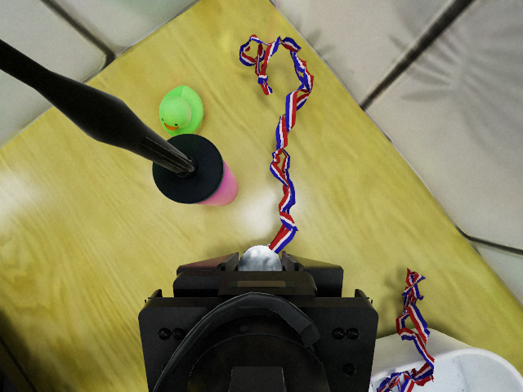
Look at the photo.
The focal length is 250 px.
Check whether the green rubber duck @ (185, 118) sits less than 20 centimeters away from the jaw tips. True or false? True
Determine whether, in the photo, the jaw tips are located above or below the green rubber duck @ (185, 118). Below
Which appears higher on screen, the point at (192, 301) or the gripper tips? The gripper tips
